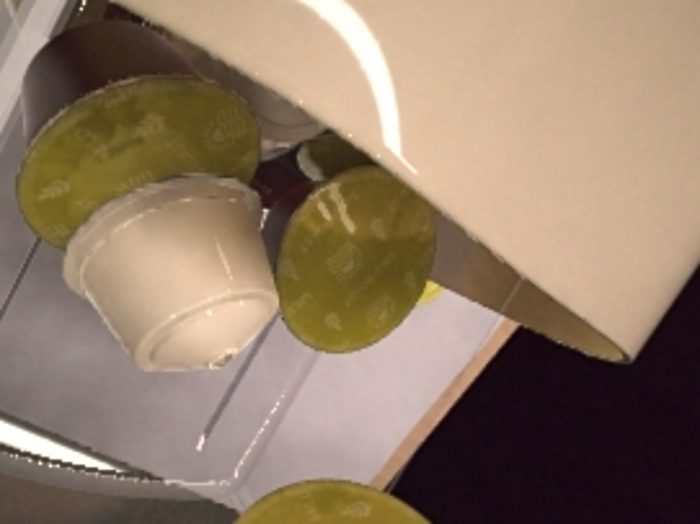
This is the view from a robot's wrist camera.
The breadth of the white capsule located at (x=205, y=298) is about 50 millimetres.
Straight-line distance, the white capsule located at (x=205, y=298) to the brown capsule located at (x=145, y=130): 34 millimetres.
